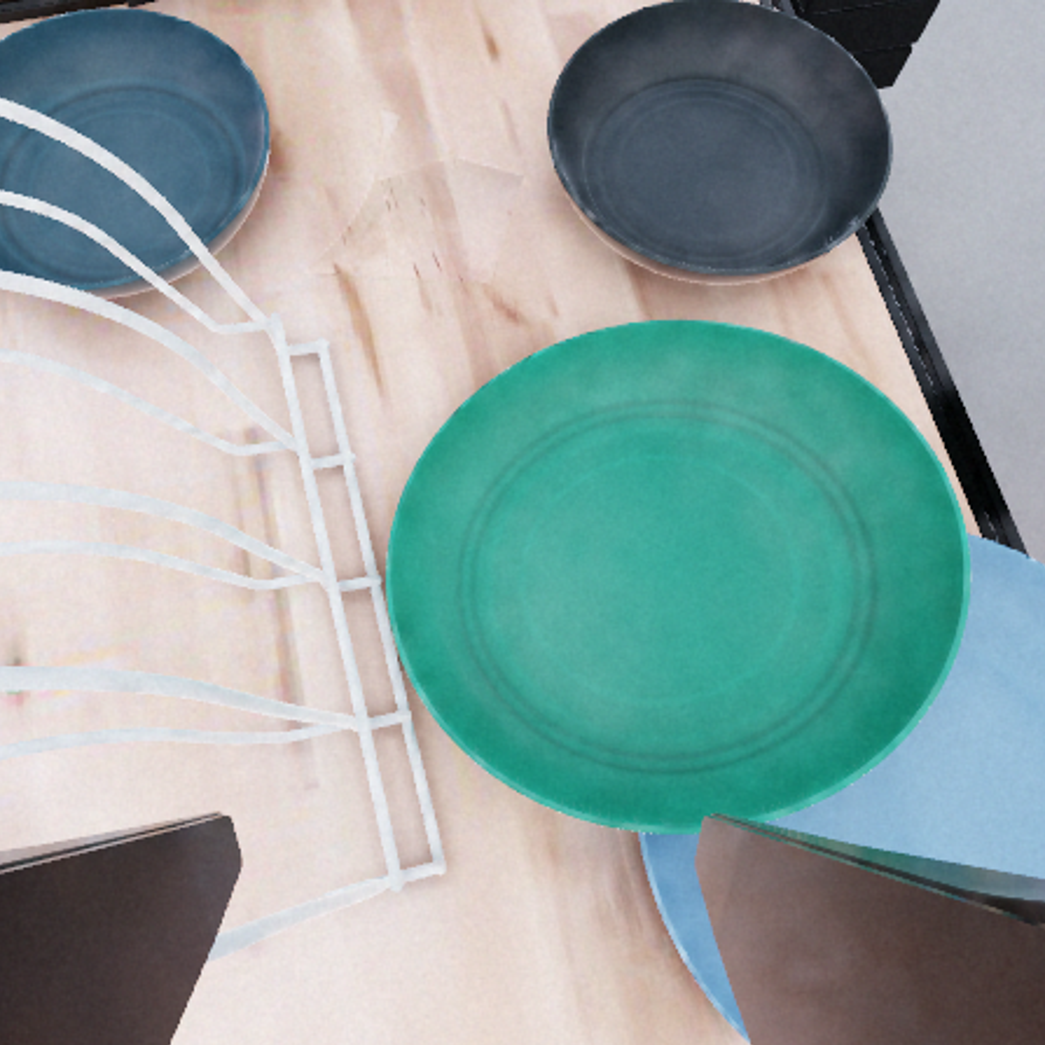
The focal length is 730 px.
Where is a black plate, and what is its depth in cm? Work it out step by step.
Location: (793, 167)
Opposite edges: (547, 142), (892, 142)
Apparent size = 892 − 547 = 345 px
True size ≈ 19.5 cm
Distance = focal length × true size / apparent size = 730 × 19.5 / 345 = 41.3 cm
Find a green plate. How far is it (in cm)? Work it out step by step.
Location: (690, 564)
Opposite edges: (386, 577), (970, 577)
Apparent size = 970 − 386 = 584 px
True size ≈ 25.2 cm
Distance = focal length × true size / apparent size = 730 × 25.2 / 584 = 31.5 cm
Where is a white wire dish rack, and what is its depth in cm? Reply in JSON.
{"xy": [19, 679], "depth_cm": 15.1}
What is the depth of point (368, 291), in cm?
41.7
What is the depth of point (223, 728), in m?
0.354
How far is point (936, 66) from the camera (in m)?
1.482
